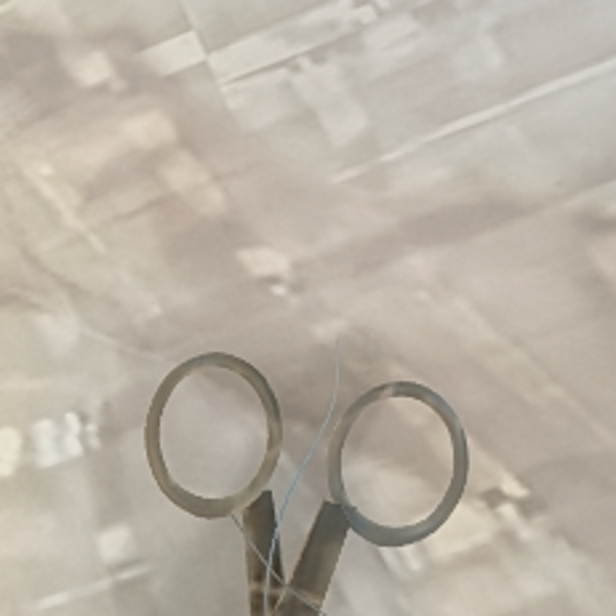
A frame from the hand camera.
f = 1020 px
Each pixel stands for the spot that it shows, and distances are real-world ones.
[INFO] pixel (174, 185)–pixel (553, 145) distance: 6.3 cm
[INFO] pixel (553, 145) depth value: 16.7 cm
[INFO] direct distance the small silver scissors at (268, 604)–pixel (241, 452): 2.4 cm
[INFO] distance camera to pixel (580, 57): 16.7 cm
[INFO] depth of the small silver scissors at (268, 604): 17.0 cm
[INFO] depth at pixel (241, 452): 17.0 cm
[INFO] pixel (390, 254) depth estimate: 16.9 cm
